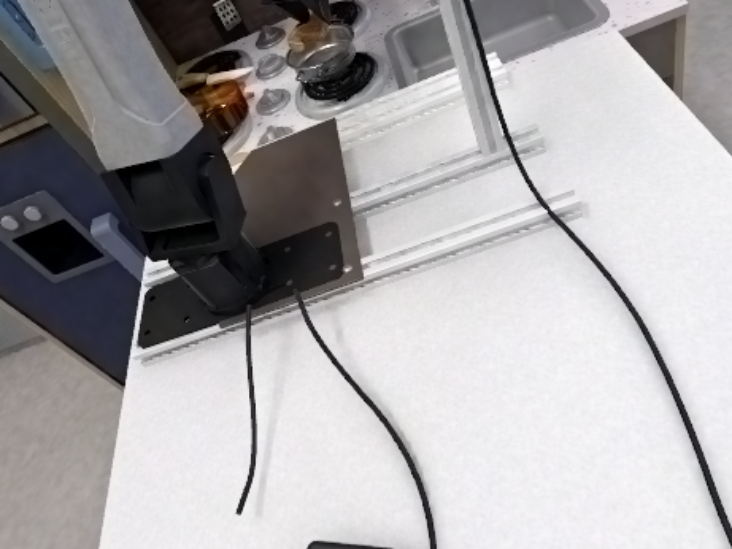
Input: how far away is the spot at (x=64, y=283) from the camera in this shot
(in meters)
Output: ~0.856 m
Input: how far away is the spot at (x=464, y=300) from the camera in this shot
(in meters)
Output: ~0.463 m
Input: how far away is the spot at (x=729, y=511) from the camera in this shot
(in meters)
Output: ~0.323 m
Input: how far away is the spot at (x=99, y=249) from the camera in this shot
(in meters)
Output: ~0.813 m
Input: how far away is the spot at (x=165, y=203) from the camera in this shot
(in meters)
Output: ~0.438 m
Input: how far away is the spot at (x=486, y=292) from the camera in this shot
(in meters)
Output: ~0.460 m
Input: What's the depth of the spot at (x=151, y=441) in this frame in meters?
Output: ~0.487 m
